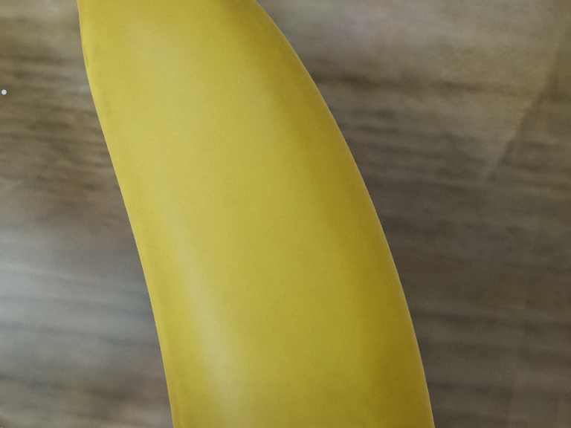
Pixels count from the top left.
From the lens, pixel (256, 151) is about 60 mm away.
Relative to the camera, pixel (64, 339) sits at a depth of 138 mm.
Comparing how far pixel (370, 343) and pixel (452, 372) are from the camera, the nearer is pixel (370, 343).
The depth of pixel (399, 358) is 63 mm.
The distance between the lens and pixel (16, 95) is 140 mm.
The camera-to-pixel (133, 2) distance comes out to 64 mm.
